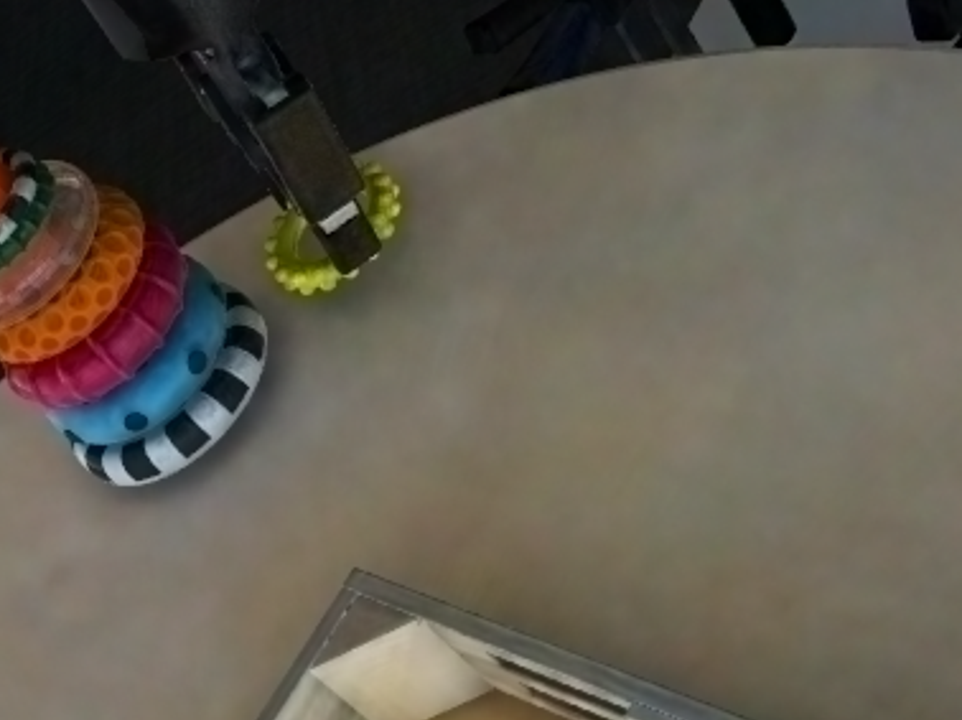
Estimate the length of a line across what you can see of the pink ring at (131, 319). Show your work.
Real size ~ 8.7 cm
Edge pixels: (36, 401), (180, 254)
Size in the image = sqrt((180 - 36)**2 + (401 - 254)**2) = 206 px
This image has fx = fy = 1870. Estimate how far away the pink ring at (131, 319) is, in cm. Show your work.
Depth = focal length * real size / size in the image = 1870 * 8.7 / 206 = 79.0 cm
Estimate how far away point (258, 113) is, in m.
0.702
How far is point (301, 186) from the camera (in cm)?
72.6
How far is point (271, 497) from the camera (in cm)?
77.8
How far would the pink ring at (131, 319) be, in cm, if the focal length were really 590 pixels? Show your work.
Depth = focal length * real size / size in the image = 590 * 8.7 / 206 = 24.9 cm
